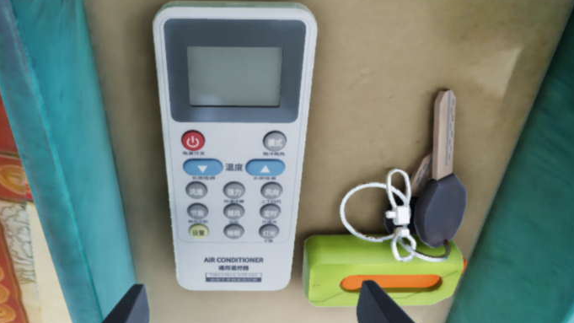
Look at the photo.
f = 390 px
> distance camera the remote control
Approximately 15.1 centimeters.
> 11 centimeters wide hole, the remote control pass or not
Yes.
